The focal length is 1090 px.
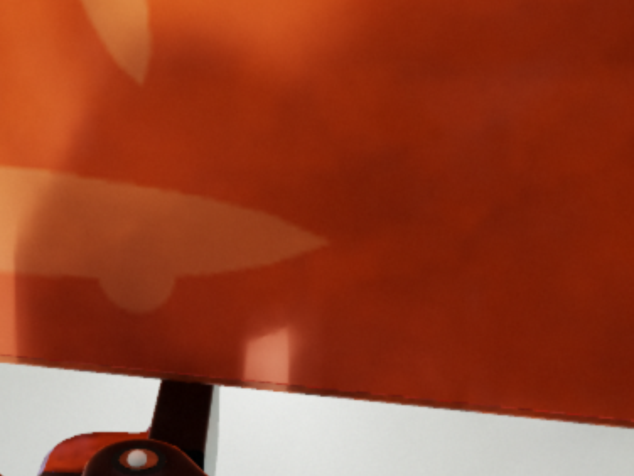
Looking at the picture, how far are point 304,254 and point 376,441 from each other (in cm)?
13.2

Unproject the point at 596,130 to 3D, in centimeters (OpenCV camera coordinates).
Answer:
(3.0, -1.2, 12.0)

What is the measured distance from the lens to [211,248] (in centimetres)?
12.9

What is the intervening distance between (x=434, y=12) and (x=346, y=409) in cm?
14.6

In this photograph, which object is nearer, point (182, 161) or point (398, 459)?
point (182, 161)

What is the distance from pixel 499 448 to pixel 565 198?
13.6 cm

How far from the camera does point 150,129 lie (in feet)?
0.411

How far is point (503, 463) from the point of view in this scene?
25.0 cm

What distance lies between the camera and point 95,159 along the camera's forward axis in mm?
127

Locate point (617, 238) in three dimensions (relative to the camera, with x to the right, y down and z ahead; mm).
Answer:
(34, 0, 124)

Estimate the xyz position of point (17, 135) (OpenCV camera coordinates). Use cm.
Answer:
(-3.5, -1.2, 12.7)

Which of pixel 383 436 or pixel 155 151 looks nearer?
pixel 155 151

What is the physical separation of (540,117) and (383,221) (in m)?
0.021

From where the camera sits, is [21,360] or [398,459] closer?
[21,360]

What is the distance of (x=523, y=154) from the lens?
122 mm

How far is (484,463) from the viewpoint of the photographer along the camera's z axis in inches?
9.85

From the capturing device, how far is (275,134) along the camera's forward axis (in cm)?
12.4

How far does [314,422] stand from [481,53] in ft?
0.485

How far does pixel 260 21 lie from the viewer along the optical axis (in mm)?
120

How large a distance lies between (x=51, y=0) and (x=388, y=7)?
1.48 inches

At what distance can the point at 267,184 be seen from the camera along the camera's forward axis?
0.126m
